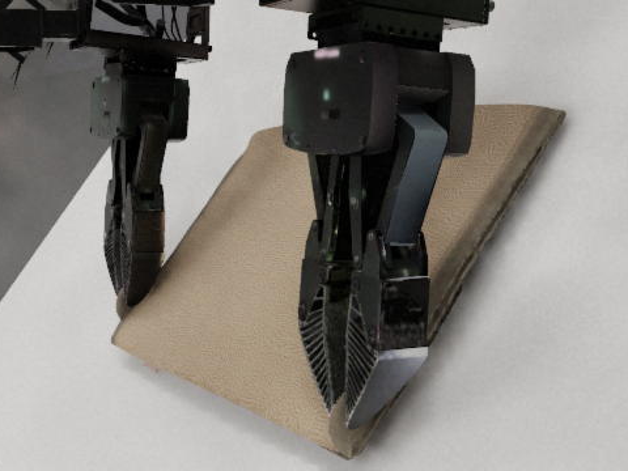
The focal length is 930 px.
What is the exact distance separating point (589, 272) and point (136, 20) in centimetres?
42.3

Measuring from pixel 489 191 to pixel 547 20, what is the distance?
0.147 m

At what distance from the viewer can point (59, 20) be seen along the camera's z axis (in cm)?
66.3

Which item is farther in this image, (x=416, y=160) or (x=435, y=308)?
(x=435, y=308)

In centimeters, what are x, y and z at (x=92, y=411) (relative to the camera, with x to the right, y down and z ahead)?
(-17.1, 13.6, 71.5)

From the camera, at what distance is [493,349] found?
0.434 metres

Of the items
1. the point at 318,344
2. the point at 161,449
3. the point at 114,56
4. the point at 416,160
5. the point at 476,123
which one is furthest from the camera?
the point at 114,56

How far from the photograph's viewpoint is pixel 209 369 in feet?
1.887

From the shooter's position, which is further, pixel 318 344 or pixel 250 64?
pixel 250 64

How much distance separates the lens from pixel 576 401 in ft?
1.251

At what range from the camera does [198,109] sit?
37.98 inches

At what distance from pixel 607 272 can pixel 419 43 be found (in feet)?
0.429

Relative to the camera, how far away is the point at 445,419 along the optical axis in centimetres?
43.0

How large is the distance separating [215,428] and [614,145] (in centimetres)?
28.6

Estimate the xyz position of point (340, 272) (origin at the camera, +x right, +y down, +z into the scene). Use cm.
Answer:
(1.3, 1.8, 44.3)

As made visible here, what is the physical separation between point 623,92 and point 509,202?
0.080 meters

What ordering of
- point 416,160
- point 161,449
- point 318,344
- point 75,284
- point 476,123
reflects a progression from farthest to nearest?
point 75,284 → point 161,449 → point 476,123 → point 318,344 → point 416,160

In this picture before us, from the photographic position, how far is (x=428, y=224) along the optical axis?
0.504 meters

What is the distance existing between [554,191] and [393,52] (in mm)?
130

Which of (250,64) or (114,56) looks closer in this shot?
(114,56)

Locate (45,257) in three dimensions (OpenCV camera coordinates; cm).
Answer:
(-30.5, 2.5, 105.3)

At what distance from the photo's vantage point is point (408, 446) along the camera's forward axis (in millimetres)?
437

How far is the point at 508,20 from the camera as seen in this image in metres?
0.605
